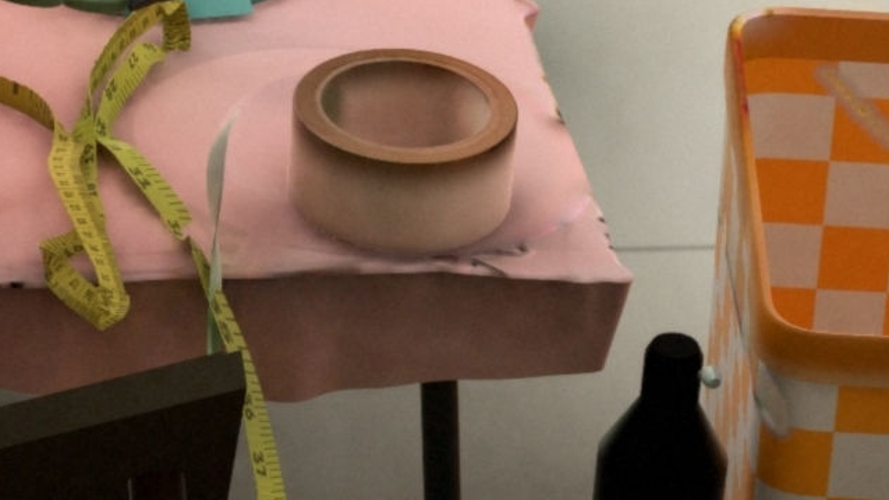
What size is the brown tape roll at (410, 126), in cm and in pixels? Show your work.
Real size ~ 10.0 cm
Edges: (290, 141), (514, 159)
Size in pixels = sqrt((514 - 290)**2 + (159 - 141)**2) = 225 px
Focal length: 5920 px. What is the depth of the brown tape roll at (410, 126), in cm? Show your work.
Distance = focal length * real size / size in pixels = 5920 * 10.0 / 225 = 263.1 cm
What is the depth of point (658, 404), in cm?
266.4
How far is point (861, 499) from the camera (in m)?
2.71
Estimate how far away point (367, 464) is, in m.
3.02
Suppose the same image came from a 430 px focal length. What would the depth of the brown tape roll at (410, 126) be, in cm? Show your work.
Distance = focal length * real size / size in pixels = 430 * 10.0 / 225 = 19.1 cm
